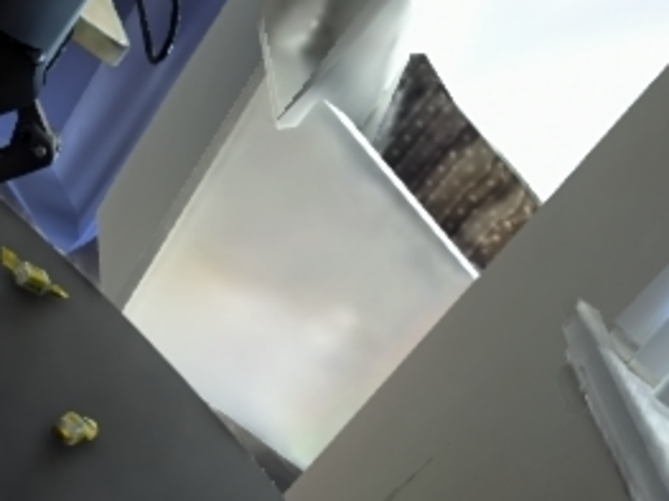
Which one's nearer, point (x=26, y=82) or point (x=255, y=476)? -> point (x=26, y=82)
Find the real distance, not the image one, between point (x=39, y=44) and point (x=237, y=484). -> about 42.6 centimeters
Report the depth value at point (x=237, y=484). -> about 124.8 centimeters
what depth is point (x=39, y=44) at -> about 90.3 centimeters
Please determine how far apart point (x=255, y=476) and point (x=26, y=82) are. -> about 43.6 centimeters
